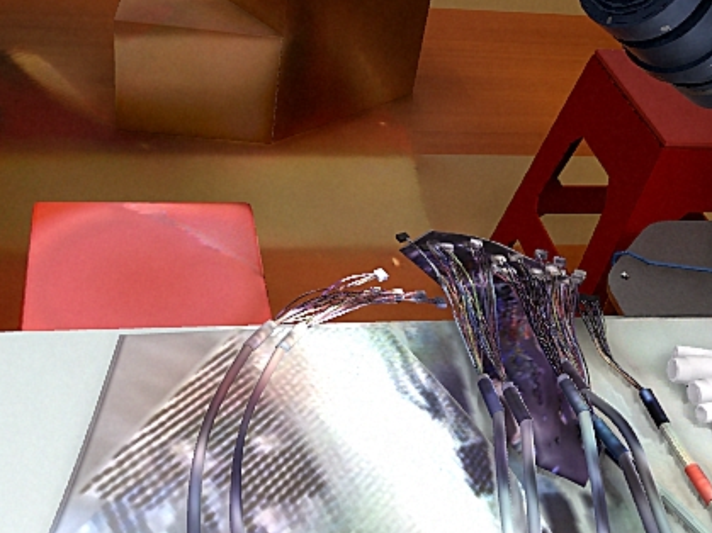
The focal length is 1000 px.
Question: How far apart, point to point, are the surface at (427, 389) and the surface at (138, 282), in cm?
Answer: around 50.2 centimetres

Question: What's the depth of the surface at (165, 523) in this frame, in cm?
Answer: around 48.5 centimetres

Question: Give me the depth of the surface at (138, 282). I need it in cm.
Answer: around 100.6 centimetres

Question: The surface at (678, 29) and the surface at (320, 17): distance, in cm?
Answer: around 151.3 centimetres

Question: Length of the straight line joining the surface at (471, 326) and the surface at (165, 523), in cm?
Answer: around 22.7 centimetres

